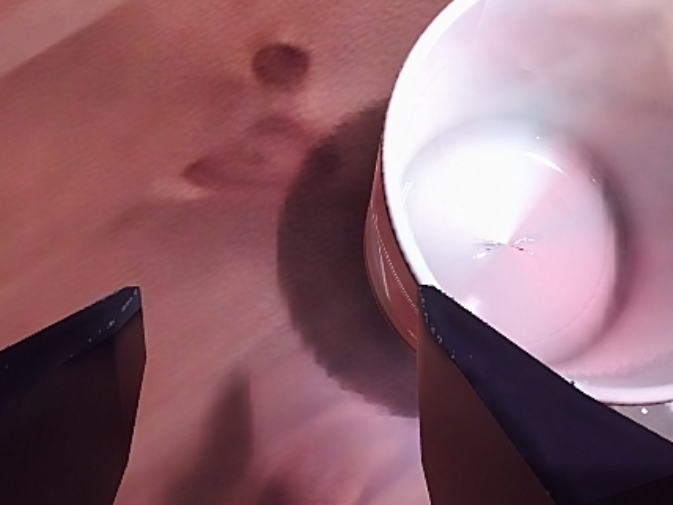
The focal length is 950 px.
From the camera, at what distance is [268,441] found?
23.0cm

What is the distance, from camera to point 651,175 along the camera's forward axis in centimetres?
22.2

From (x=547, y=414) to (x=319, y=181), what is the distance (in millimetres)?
166

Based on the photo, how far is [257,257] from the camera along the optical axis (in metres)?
0.237

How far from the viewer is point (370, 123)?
24.6 cm

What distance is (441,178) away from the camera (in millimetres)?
238

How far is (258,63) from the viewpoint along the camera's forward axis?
0.246 meters

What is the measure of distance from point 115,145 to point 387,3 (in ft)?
0.266

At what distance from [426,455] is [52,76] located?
17.0 centimetres

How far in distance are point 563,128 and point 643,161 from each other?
23 millimetres

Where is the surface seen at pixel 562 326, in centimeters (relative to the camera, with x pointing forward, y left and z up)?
(23.4, -5.5, -1.8)

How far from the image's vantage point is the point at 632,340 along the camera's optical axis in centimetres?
21.0

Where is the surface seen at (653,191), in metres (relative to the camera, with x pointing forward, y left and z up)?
(0.223, -0.075, 0.015)

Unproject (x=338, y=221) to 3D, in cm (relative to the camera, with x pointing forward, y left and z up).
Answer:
(24.1, -0.1, 0.8)

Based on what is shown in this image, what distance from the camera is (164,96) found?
24.3 centimetres

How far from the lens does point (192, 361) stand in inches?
9.11
